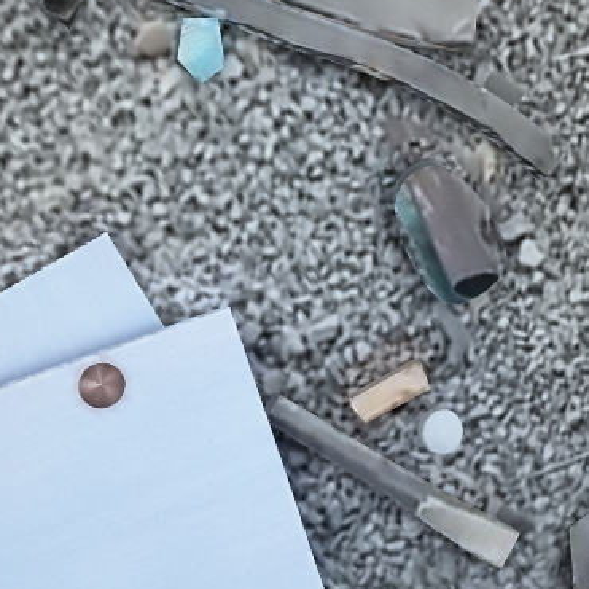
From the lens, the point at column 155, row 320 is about 25.5 inches away.
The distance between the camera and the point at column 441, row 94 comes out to 27.3 inches.
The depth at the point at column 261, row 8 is 26.1 inches.
